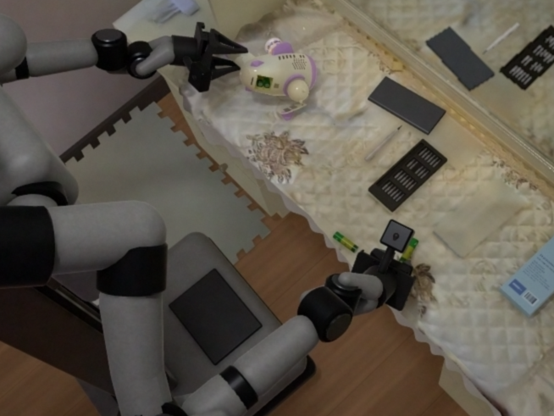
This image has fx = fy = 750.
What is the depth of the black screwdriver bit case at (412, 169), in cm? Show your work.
Real size ≈ 14.8 cm
Edges: (379, 201), (435, 149)
Apparent size = √((435 − 379)² + (201 − 149)²) = 76 px
Depth = focal length × real size / apparent size = 750 × 14.8 / 76 = 146.1 cm
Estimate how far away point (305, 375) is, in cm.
186.4
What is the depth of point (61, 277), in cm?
110.7
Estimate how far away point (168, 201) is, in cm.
220.0
